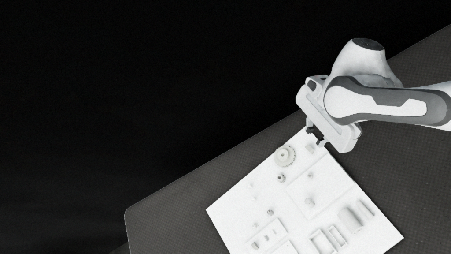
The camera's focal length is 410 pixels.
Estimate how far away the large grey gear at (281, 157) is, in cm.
115.5
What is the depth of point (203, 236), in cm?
118.4
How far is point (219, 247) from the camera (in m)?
1.146
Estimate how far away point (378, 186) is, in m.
1.008
